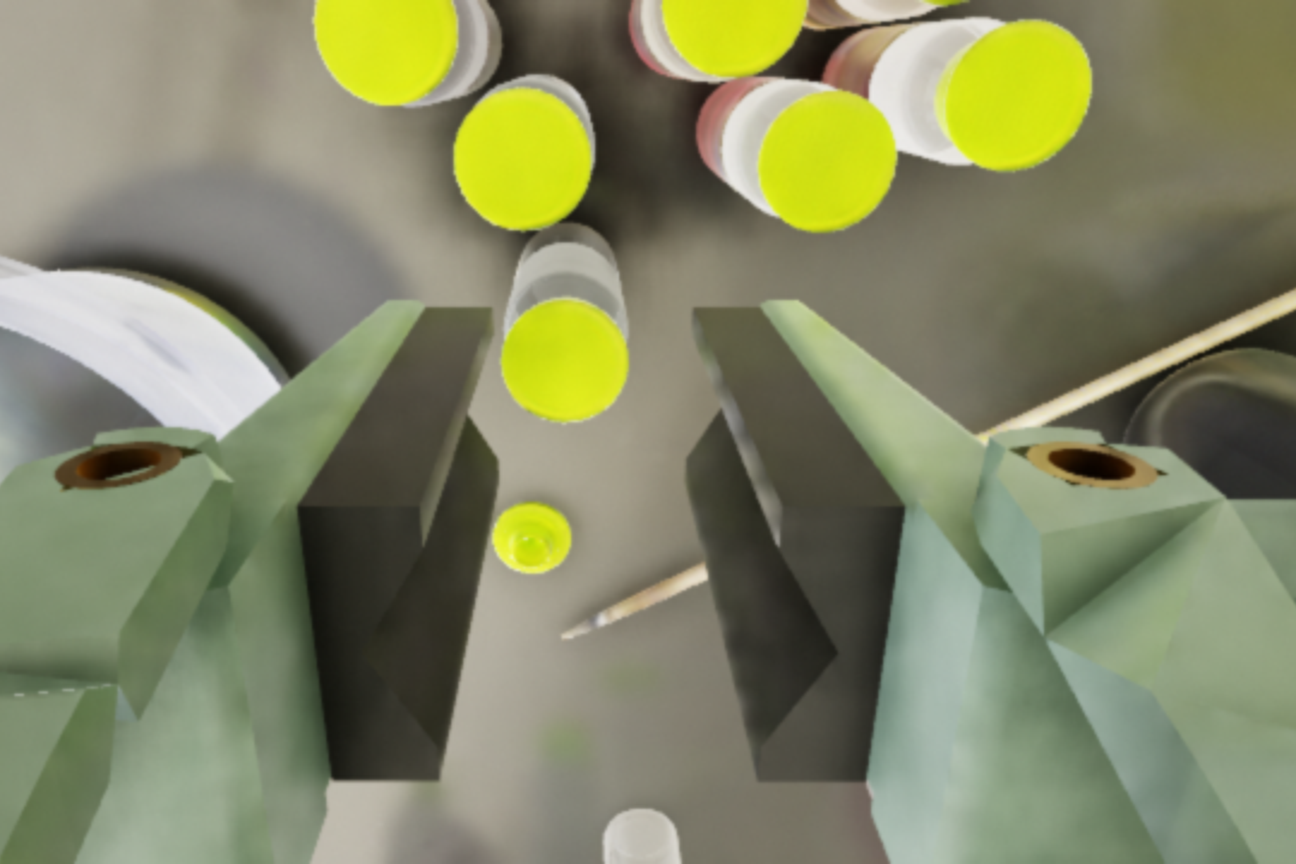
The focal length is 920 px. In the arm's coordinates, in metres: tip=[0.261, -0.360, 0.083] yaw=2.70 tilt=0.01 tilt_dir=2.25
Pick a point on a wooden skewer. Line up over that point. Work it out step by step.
Wooden skewer: at (1021, 421)
Where the gripper would land: (590, 359)
Offset right in the picture ≈ 0.086 m
Offset up in the picture ≈ -0.031 m
Picture right, in the arm's axes = (cos(yaw), sin(yaw)) = (cos(2.70), sin(2.70)) = (-0.904, 0.427)
Picture up, in the arm's axes = (-sin(yaw), cos(yaw)) = (-0.427, -0.904)
Move = offset right × picture right + offset up × picture up = 0.086 × (-0.904, 0.427) + (-0.031) × (-0.427, -0.904) = (-0.065, 0.065) m
Goal = tip + move = (0.261, -0.360) + (-0.065, 0.065) = (0.196, -0.295) m
Distance to move = √((-0.065)² + 0.065²) = 0.092 m
Lined up to begin with (within 0.02 m)? 0.092 ≥ 0.02, so no
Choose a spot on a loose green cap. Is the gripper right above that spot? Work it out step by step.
Loose green cap: at (534, 543)
Where the gripper would land: (590, 359)
Offset right in the picture ≈ -0.011 m
Offset up in the picture ≈ -0.058 m
Picture right, in the arm's axes = (cos(yaw), sin(yaw)) = (cos(2.70), sin(2.70)) = (-0.904, 0.427)
Picture up, in the arm's axes = (-sin(yaw), cos(yaw)) = (-0.427, -0.904)
Move = offset right × picture right + offset up × picture up = -0.011 × (-0.904, 0.427) + (-0.058) × (-0.427, -0.904) = (0.035, 0.048) m
Goal = tip + move = (0.261, -0.360) + (0.035, 0.048) = (0.296, -0.312) m
Distance to move = √(0.035² + 0.048²) = 0.059 m
Lined up (within 0.02 m)? 0.059 ≥ 0.02, so no
